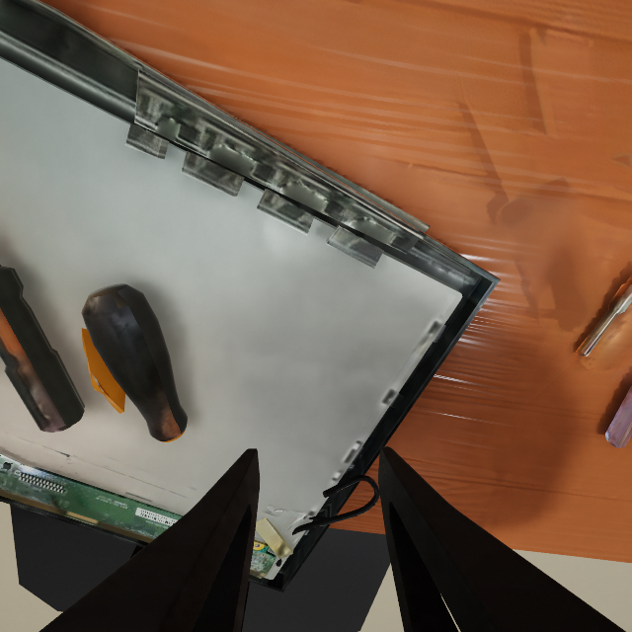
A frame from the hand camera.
From the camera's viewpoint, the farther of pixel (22, 17) and the green circuit board near (59, 493) is the green circuit board near (59, 493).
Of the two, pixel (227, 581) and the tan tape near (267, 528), the one nearest the camera is pixel (227, 581).
The distance from the camera to the black cable near (308, 525) is 19.2 cm.
Measured point to point, the tan tape near (267, 528) and pixel (22, 17) are 25.5 cm apart.
The estimated depth of pixel (360, 193) from the camera is 13.5 cm.
The camera is separated from pixel (228, 579) by 8.0 cm.
Pixel (220, 524) has a depth from the camera of 6.5 cm.
